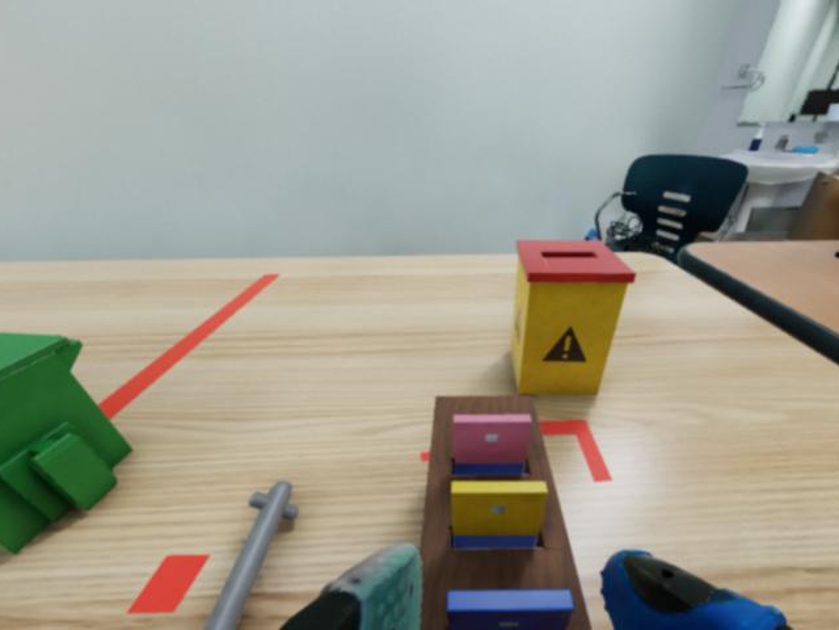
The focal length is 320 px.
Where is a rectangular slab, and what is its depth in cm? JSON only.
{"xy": [496, 515], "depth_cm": 9.1}
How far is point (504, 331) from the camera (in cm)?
30.1
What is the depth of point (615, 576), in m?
0.070
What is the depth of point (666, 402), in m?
0.223
